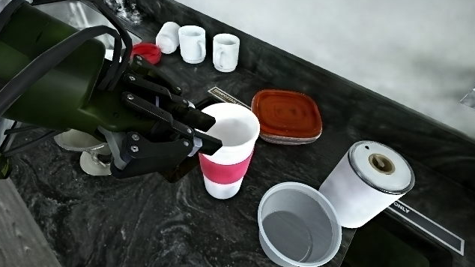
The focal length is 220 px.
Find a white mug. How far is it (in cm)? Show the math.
Location: (228, 52)
Edges: (225, 71), (226, 33)
Size in pixels = sqrt((226 - 225)^2 + (71 - 33)^2) = 38 px
True size: about 11.3 cm
Distance from the camera = focal length * true size / size in pixels = 220 * 11.3 / 38 = 65.4 cm
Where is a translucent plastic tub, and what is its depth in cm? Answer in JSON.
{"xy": [291, 227], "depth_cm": 36.9}
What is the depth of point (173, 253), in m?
0.33
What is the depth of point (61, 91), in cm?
13.2
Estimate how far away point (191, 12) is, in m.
0.73
